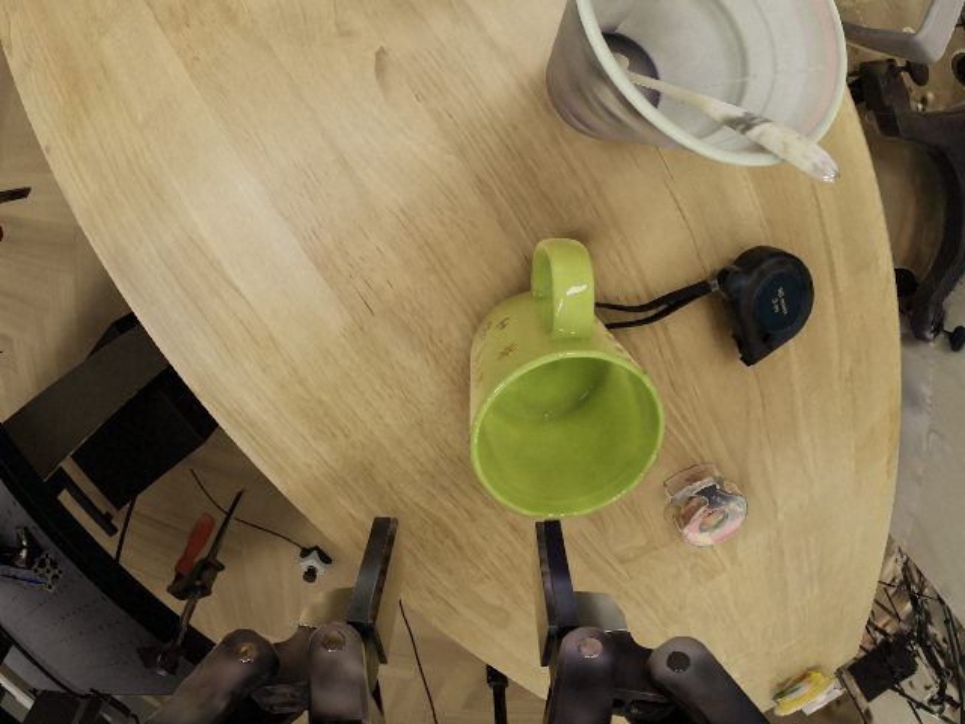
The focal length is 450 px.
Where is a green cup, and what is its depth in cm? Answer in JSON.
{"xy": [526, 435], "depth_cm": 26.0}
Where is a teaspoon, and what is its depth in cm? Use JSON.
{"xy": [781, 136], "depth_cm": 9.5}
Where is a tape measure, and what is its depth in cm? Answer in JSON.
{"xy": [762, 319], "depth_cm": 22.7}
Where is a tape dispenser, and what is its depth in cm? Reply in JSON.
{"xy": [732, 506], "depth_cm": 30.7}
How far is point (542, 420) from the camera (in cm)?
27.3
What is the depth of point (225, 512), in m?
1.18
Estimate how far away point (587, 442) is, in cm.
24.1
